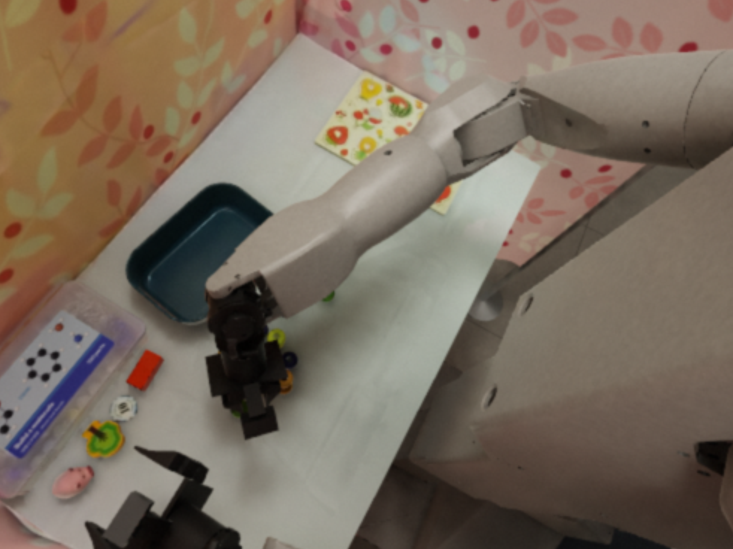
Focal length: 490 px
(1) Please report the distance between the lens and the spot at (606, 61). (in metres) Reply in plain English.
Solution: Depth: 0.568 metres.
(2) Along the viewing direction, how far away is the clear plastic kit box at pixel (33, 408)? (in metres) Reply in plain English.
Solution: 0.662 metres or so.
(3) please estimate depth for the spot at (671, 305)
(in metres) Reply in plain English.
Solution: Estimated at 0.312 metres.
